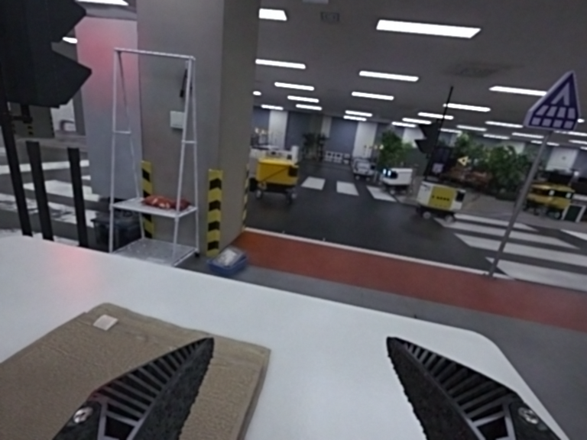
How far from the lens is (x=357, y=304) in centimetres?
198.1

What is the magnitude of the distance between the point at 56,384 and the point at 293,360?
12.49 inches

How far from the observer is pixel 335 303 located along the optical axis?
58.8 cm

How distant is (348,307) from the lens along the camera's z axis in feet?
1.907

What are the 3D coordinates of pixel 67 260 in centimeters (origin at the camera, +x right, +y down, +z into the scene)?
(-53.5, 9.7, 61.3)

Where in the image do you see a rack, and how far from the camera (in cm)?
(174, 215), 193.7 cm

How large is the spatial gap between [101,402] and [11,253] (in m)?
0.793

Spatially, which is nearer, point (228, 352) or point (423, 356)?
point (423, 356)

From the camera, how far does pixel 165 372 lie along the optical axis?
0.355ft

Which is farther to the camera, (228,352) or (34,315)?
(34,315)

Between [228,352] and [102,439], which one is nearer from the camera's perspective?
[102,439]

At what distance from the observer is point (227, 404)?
0.330m

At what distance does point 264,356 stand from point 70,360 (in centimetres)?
27.3

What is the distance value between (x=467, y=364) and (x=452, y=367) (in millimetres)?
479

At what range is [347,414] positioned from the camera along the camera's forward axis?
0.352m

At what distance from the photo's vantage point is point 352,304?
6.475 ft

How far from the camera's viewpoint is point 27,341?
0.394 meters

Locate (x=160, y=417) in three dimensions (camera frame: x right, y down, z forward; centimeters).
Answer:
(-4.7, 6.9, 9.0)
